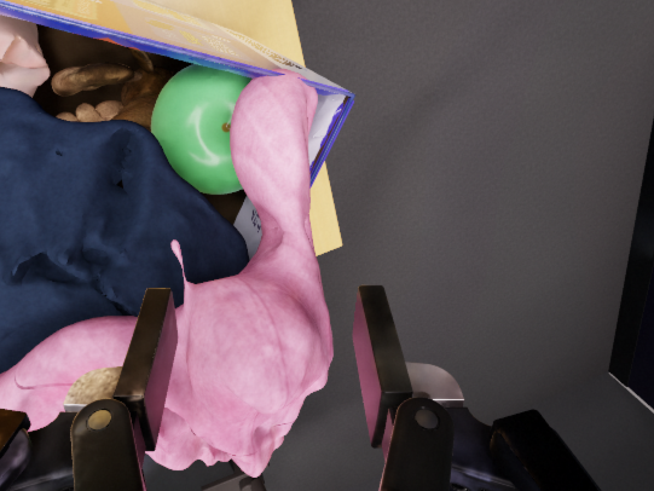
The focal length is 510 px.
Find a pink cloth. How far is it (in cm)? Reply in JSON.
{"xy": [261, 329], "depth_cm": 18.6}
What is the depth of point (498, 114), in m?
1.531
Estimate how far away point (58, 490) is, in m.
0.103
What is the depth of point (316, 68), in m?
1.300
